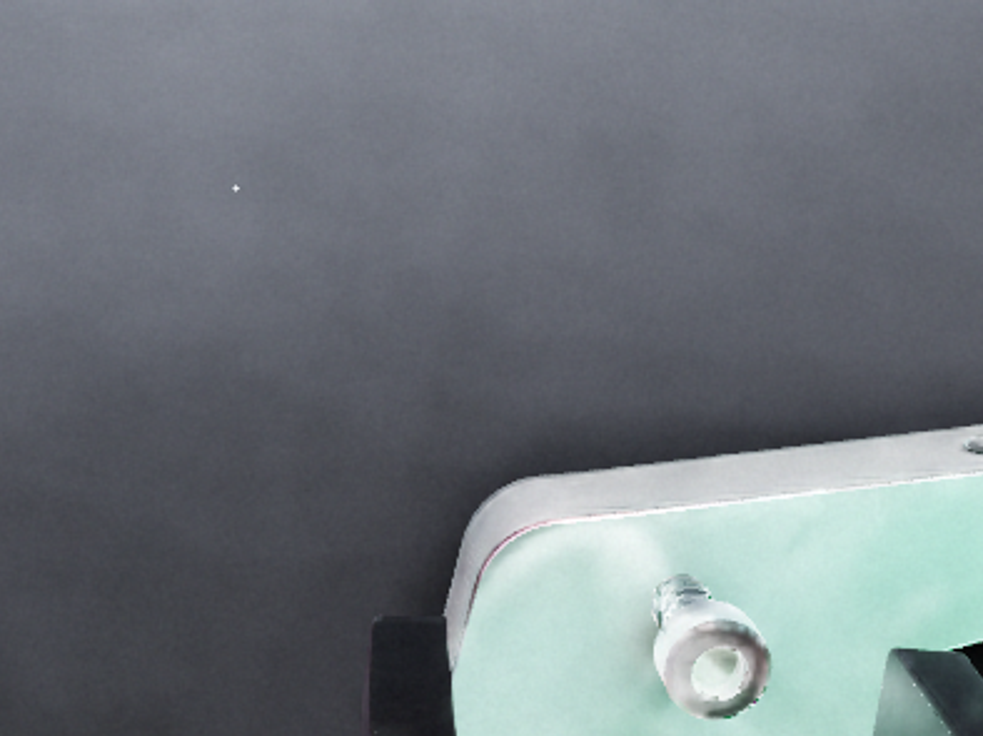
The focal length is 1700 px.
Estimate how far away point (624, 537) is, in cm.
21.1
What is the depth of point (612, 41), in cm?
21.3
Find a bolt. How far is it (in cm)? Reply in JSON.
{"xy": [714, 647], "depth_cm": 19.0}
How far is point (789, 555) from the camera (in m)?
0.212
